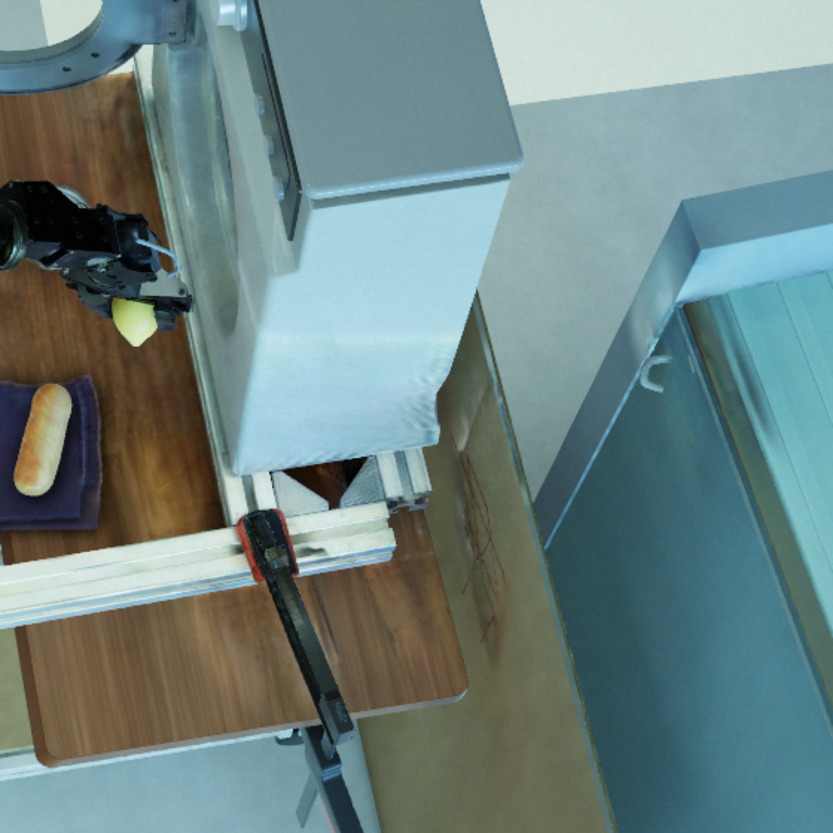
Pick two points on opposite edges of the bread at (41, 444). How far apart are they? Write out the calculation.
Actual size ≈ 9.8 cm
Opposite edges: (29, 495), (57, 384)
Size in pixels = √((57 − 29)² + (495 − 384)²) = 114 px
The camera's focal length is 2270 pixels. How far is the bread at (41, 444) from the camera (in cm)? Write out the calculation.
Distance = focal length × actual size / size in pixels = 2270 × 9.8 / 114 = 195.1 cm
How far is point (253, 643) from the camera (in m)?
1.805
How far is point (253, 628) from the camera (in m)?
1.809
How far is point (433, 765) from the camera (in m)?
2.164
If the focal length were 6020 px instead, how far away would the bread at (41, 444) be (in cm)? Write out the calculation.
Distance = focal length × actual size / size in pixels = 6020 × 9.8 / 114 = 517.5 cm
